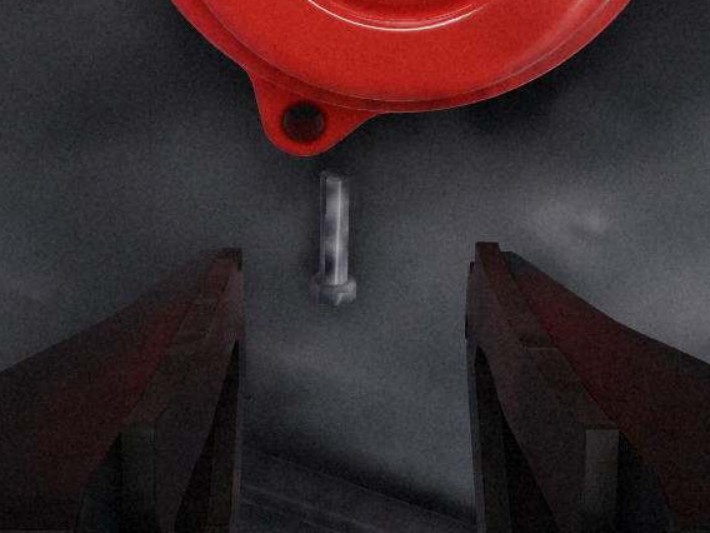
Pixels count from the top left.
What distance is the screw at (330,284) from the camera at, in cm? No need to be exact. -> 19 centimeters
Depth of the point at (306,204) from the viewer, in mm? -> 194 millimeters
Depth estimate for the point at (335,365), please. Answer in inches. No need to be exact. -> 8 inches
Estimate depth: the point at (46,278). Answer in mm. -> 200 millimeters
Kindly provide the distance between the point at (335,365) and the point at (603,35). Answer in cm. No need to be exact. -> 6 centimeters
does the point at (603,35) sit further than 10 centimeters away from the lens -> yep
